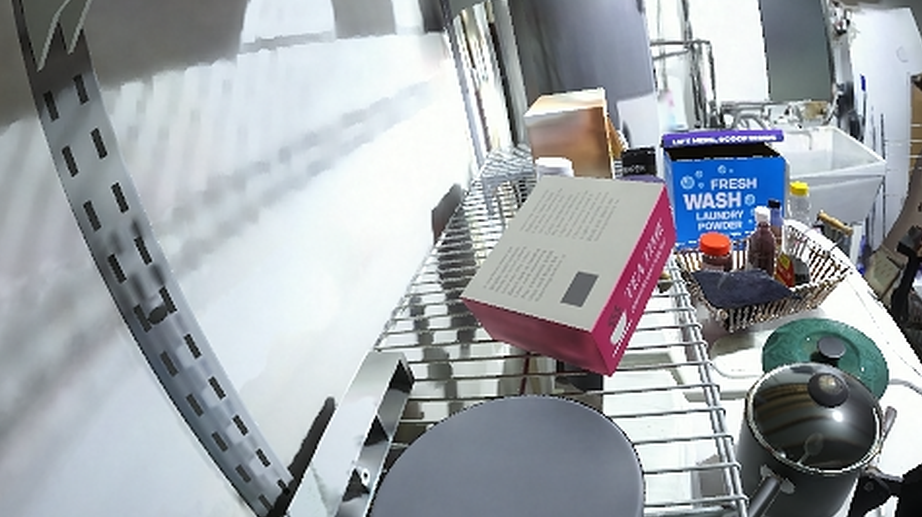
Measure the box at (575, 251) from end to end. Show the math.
True span ~ 16.1 cm
Opposite edges: (530, 351), (609, 178)
Span in pixels = sqrt((609 - 530)**2 + (351 - 178)**2) = 190 px
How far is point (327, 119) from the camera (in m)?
0.436
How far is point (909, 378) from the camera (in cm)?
58.1
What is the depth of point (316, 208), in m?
0.413
